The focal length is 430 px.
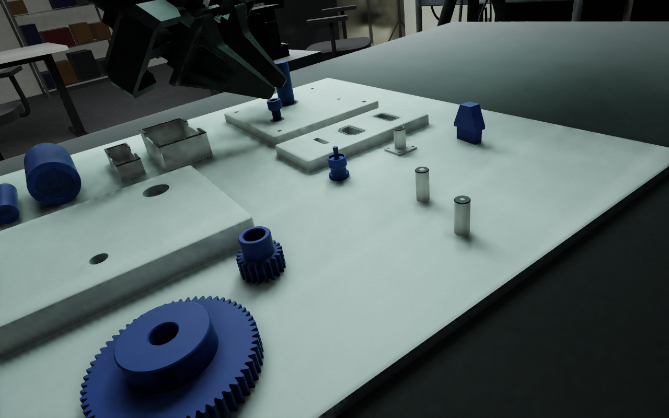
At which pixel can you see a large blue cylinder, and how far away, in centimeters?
[57, 169], 30.2 centimeters

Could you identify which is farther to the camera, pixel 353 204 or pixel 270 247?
pixel 353 204

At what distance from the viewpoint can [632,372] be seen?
0.473 feet

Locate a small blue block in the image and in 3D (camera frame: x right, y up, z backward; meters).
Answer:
(469, 123), at (0.094, 0.060, -0.300)

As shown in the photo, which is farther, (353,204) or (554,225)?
(353,204)

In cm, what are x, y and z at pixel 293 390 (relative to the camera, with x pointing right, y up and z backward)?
(-1.4, -6.2, -14.8)

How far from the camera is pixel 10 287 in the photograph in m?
0.203

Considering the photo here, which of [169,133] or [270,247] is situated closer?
[270,247]

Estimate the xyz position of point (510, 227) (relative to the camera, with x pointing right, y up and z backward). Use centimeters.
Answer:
(8.7, -0.9, -21.3)

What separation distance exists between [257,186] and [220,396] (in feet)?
0.571

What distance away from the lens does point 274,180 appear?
0.299m

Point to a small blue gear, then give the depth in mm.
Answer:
[262,257], 198 mm

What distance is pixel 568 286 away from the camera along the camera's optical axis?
0.599 feet

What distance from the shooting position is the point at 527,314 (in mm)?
172

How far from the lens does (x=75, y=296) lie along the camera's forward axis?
7.52 inches

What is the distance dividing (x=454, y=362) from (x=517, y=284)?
0.052 metres

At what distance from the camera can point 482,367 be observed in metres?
0.154

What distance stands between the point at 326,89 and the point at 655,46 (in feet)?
1.236

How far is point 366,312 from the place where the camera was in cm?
17.6
